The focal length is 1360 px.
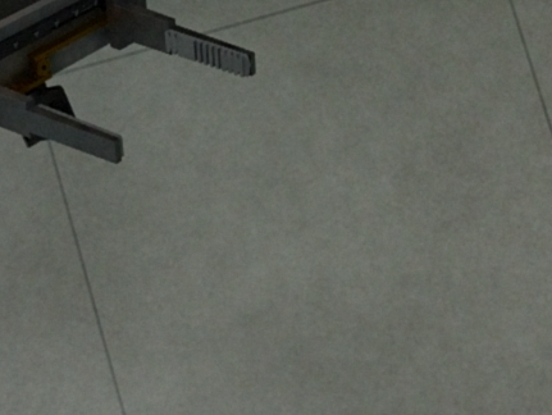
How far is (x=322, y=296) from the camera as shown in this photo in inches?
65.39

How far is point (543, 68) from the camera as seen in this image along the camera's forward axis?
169.3 centimetres

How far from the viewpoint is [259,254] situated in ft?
5.44

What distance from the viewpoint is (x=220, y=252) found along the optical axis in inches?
65.16

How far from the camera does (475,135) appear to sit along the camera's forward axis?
66.26 inches

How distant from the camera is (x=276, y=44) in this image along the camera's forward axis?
1671 mm

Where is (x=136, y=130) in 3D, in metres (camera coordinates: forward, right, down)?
(1.655, -0.171, -0.095)

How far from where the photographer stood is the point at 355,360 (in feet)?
5.45

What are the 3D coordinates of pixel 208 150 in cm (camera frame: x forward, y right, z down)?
(166.0, -8.3, -7.0)

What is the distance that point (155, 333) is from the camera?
1.65 meters

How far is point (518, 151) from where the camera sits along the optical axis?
168.6 cm

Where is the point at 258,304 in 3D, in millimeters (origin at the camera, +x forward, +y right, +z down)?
(1655, -22, 116)
